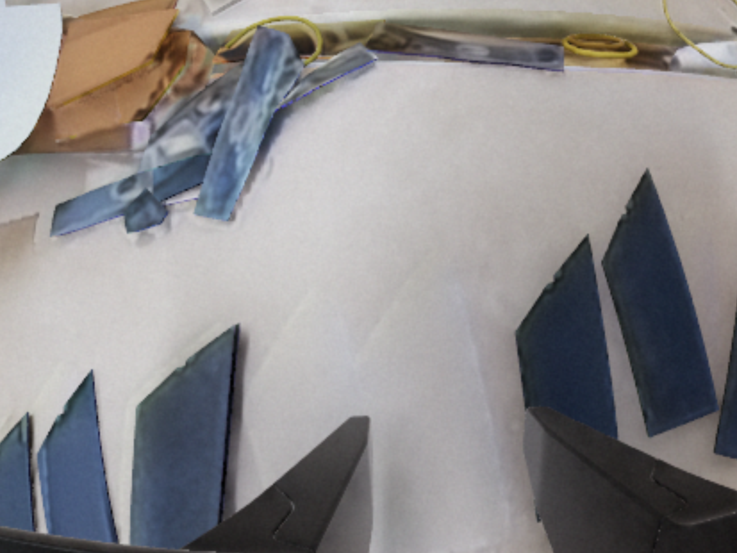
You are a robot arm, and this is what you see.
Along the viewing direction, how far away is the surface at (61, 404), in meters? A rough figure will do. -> Approximately 0.13 m.
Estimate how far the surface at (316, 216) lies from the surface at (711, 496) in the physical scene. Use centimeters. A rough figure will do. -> Approximately 11 cm.
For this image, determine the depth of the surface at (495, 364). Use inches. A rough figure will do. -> Approximately 5 in.
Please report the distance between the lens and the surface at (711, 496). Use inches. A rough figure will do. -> Approximately 2 in.
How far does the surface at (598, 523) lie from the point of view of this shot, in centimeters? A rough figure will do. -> Approximately 7 cm.
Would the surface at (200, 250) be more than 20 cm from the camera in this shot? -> No.
